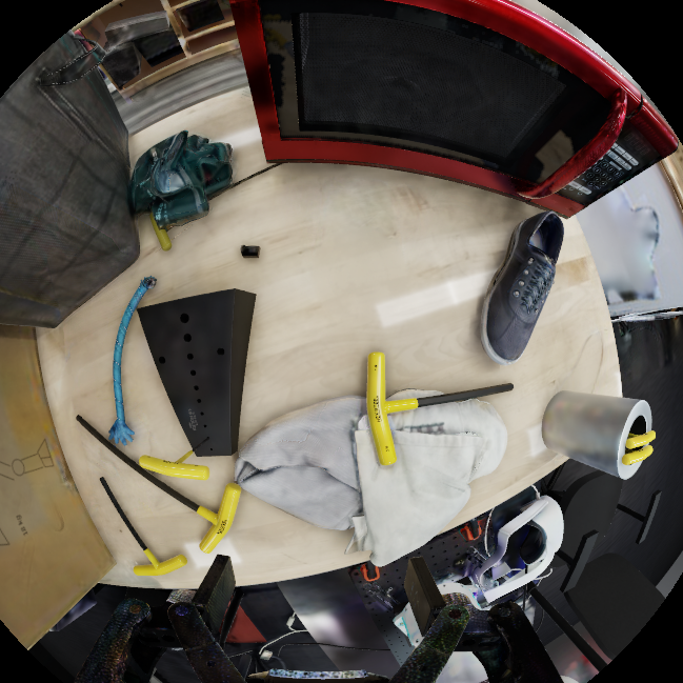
Between the surface at x=294, y=409 and the microwave at x=380, y=56, the one lying at greater depth is the surface at x=294, y=409.
The white grey cloth at x=447, y=453 sits 30.2 centimetres from the camera.
From the viewpoint of this photo, the black stand at x=216, y=341 is 29.2 centimetres away.
Relative to the camera, the surface at x=168, y=194 sits at a depth of 28.4 centimetres.
The grey sneaker shoe at x=514, y=304 appears at a camera distance of 30.8 centimetres.
